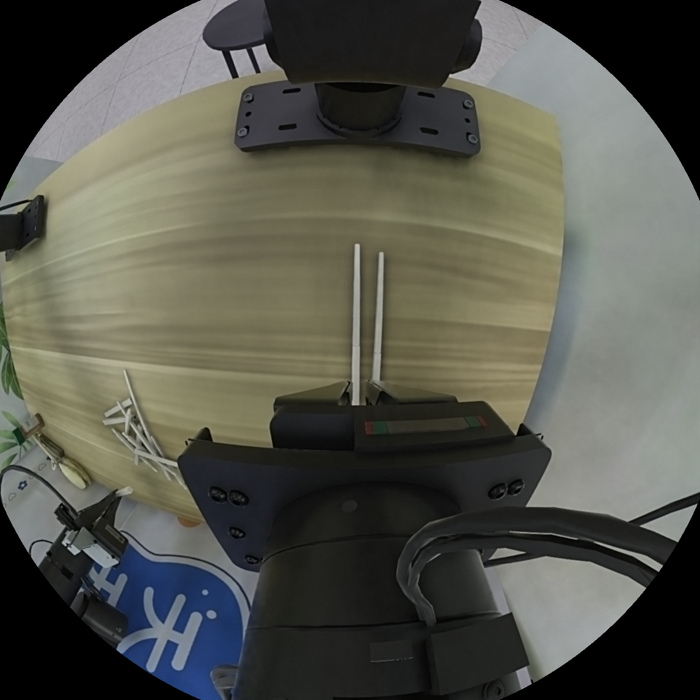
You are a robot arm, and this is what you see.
Taking depth into account, pixel (477, 429) and the utensil @ (81, 473) are 69.0 cm apart.
Of the two, pixel (245, 540) and the utensil @ (81, 473), the one nearest the camera is pixel (245, 540).
Measured from the camera, pixel (477, 429) is 6.2 cm away.
From the lens, pixel (625, 325) is about 12.5 cm away.
